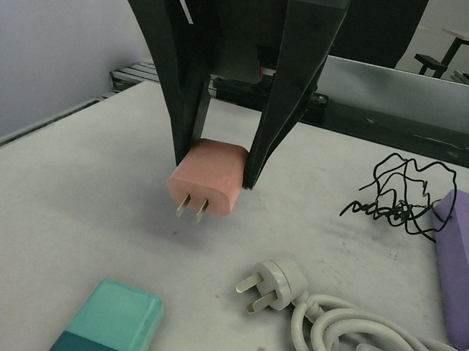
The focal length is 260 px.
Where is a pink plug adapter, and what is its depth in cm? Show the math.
Location: (209, 167)
Edge pixels: (172, 174), (240, 188)
Apparent span = sqrt((240 - 172)**2 + (188 - 174)**2) = 69 px
True span ~ 4.5 cm
Depth = focal length * true span / apparent span = 260 * 4.5 / 69 = 17.0 cm
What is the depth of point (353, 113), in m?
0.473
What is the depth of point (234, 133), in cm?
36.6
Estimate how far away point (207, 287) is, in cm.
18.6
